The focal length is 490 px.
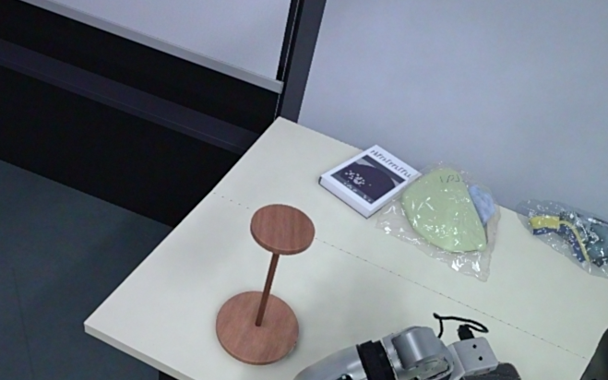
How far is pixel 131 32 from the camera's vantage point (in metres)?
1.516

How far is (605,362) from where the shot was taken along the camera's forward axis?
1.244 feet

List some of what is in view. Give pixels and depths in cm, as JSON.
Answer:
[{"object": "brown wooden stand", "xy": [265, 334], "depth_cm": 83.6}, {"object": "book", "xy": [363, 177], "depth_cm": 121.5}, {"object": "clear plastic bag", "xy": [586, 235], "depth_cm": 117.6}]

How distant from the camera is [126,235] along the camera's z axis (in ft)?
6.463

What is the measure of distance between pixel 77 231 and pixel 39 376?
1.994 feet

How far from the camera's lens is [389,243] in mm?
1094

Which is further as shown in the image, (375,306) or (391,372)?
(375,306)

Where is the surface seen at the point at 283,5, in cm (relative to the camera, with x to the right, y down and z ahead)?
(-5.4, -49.6, 132.7)

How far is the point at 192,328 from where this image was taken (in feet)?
2.723

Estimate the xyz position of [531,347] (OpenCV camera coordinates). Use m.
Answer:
(0.447, 0.309, 0.950)

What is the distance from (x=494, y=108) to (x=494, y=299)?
499mm

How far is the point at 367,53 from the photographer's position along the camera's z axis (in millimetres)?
1291

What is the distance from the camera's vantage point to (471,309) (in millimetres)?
994

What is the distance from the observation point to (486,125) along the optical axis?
1281mm

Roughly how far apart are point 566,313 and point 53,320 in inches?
59.67

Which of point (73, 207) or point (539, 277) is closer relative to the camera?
point (539, 277)

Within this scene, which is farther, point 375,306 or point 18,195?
point 18,195

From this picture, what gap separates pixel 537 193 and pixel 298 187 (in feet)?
2.202
